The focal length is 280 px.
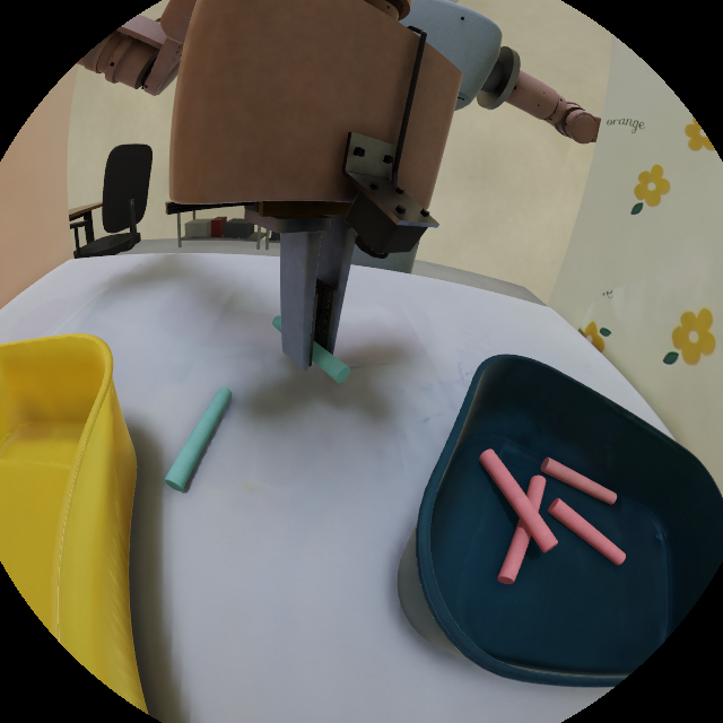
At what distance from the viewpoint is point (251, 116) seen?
0.199 ft

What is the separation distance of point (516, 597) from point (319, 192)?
8.04 inches

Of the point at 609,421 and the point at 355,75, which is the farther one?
the point at 609,421

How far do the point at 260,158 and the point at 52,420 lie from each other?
0.20 metres

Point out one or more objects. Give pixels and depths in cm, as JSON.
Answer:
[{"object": "green chalk stick", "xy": [338, 371], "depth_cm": 15.7}, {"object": "pink chalk stick", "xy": [602, 495], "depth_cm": 13.5}]

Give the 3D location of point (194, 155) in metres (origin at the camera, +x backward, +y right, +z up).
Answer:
(-0.062, -0.053, 0.065)

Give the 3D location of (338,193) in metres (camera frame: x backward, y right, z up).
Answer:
(-0.103, -0.010, 0.069)

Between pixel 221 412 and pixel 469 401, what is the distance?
0.14 metres

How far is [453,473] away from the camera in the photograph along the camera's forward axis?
151 millimetres

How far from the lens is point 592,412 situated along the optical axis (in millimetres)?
139

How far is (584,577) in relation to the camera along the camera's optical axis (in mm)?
93

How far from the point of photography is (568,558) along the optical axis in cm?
10.5

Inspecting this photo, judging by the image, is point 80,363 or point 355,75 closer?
point 355,75

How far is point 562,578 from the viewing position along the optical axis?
9.6 cm

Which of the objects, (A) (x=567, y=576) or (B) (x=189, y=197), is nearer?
(B) (x=189, y=197)

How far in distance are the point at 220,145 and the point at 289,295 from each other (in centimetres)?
9.2

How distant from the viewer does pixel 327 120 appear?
0.254ft

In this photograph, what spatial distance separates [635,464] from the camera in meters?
0.13
